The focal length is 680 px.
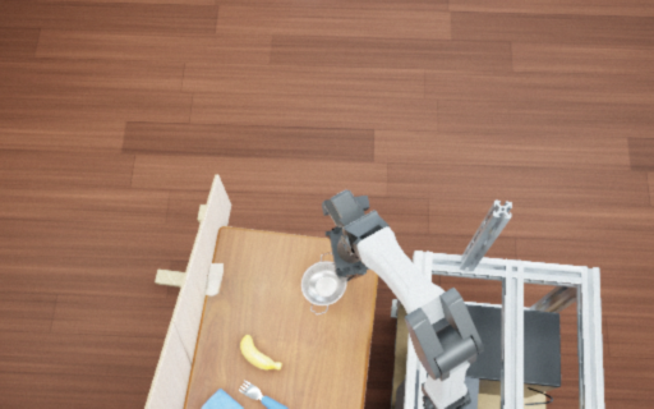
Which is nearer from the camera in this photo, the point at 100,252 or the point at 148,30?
the point at 100,252

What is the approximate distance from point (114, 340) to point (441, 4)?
161.7 cm

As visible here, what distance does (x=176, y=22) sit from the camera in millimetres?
2492

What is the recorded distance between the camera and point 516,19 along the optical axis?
2468 mm

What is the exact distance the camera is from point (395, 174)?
7.440 ft

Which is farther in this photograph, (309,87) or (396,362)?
(309,87)

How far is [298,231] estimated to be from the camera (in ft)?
7.23

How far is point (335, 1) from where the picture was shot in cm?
251.0

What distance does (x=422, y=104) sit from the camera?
2.36 meters

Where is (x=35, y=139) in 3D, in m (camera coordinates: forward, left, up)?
(2.338, 0.997, 0.220)

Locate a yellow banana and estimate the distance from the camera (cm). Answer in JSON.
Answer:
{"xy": [247, 350], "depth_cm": 143.4}

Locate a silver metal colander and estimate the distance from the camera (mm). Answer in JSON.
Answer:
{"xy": [326, 280], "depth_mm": 1465}

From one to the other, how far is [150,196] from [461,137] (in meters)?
1.06

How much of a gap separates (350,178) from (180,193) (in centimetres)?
56.3

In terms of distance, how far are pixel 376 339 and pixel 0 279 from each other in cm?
119.9

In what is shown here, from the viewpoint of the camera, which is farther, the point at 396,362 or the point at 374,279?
the point at 396,362

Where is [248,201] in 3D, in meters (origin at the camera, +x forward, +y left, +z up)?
(2.245, 0.258, 0.010)

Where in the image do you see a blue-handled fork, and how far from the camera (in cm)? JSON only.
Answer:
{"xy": [252, 393], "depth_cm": 142.9}

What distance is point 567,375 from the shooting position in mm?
2033

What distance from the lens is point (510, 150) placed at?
7.513 feet
